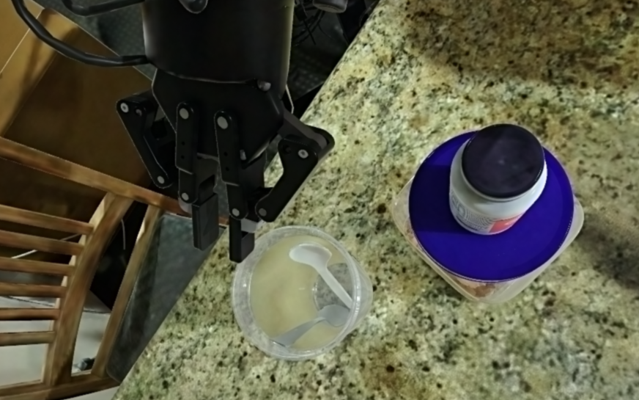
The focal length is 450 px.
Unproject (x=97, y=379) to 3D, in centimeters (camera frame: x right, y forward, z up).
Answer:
(-49.4, 97.7, -39.7)

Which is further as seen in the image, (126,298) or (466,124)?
(126,298)

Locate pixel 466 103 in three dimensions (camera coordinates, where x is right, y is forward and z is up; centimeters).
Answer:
(16.9, 53.0, 11.0)

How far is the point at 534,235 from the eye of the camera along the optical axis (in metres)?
0.322

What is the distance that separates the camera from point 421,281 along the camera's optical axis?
0.502m

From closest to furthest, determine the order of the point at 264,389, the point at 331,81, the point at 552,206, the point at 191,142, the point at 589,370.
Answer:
the point at 191,142, the point at 552,206, the point at 589,370, the point at 264,389, the point at 331,81

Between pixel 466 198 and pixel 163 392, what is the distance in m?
0.474

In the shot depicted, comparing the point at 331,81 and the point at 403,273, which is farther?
the point at 331,81

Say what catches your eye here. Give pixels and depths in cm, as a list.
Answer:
- white plastic spoon (303,254): 40.4 cm
- chair (146,281): 97.4 cm

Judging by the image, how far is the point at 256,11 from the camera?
0.206m

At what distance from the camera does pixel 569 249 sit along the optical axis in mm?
471

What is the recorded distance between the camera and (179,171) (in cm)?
27.4

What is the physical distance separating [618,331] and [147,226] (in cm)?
90.9

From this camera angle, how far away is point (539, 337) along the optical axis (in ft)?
1.511

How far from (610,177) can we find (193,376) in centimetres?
52.0

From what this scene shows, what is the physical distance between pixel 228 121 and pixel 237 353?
1.248 ft

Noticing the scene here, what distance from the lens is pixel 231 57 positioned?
0.210 meters

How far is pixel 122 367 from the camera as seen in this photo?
952mm
